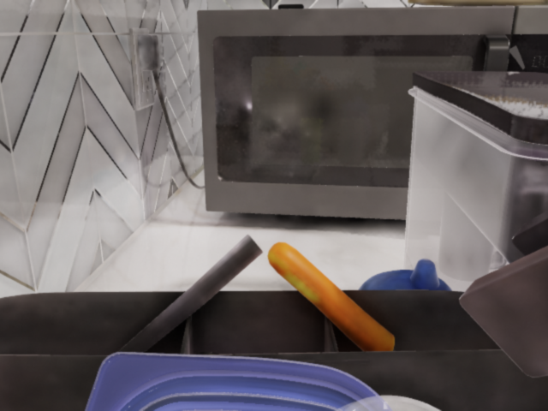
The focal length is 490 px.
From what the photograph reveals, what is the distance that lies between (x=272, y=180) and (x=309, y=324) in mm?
505

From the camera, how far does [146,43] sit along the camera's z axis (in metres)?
0.727

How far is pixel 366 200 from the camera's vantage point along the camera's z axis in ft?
2.494

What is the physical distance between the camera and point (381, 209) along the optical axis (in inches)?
29.99

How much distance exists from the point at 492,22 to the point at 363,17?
0.551ft

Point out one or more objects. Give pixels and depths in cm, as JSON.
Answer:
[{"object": "orange utensil handle", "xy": [309, 273], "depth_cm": 25.0}, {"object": "dark utensil", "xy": [142, 340], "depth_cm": 25.5}, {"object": "container lid", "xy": [503, 107], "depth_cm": 27.0}]

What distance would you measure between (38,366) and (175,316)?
68 millimetres

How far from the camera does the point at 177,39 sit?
3.049ft

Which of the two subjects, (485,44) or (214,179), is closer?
(485,44)

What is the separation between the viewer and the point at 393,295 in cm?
26.9

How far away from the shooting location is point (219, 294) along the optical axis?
26.5 cm

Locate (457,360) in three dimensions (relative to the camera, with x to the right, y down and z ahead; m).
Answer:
(0.081, 0.069, 0.221)

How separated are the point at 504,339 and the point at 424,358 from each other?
0.412ft

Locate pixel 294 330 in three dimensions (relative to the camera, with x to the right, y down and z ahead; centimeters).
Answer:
(1.2, 6.9, 27.3)

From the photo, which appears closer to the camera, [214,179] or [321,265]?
[321,265]

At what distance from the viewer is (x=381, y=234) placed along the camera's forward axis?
77.3cm

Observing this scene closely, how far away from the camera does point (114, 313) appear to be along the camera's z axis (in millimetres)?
265

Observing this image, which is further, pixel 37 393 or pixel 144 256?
pixel 144 256
